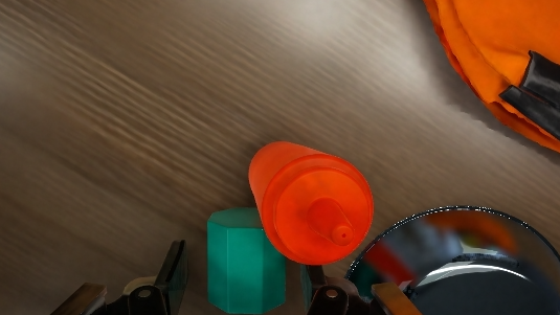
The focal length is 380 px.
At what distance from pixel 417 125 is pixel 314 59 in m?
0.064

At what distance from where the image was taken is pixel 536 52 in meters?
0.177

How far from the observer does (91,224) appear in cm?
19.9

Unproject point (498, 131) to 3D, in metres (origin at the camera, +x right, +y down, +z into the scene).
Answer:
(0.115, -0.014, 0.204)

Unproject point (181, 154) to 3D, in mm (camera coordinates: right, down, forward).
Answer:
(-52, -2, 197)

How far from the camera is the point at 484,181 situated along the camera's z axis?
0.207 meters

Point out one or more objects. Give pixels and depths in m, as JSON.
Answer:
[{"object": "green block", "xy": [250, 290], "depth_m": 0.167}, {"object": "red squeeze bottle", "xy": [299, 204], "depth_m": 0.107}]

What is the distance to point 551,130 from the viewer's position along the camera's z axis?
7.28 inches

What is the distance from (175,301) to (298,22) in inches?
5.66

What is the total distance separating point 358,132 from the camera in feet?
0.658

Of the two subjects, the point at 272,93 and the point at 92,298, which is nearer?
the point at 92,298

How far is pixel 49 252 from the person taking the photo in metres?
0.199

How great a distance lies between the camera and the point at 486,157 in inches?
8.10

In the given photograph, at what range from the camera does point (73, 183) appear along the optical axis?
7.71 inches

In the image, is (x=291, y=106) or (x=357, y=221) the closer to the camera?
(x=357, y=221)

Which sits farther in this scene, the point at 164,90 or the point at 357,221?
the point at 164,90

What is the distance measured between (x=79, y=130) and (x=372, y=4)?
0.535 feet

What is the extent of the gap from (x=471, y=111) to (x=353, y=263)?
101 millimetres
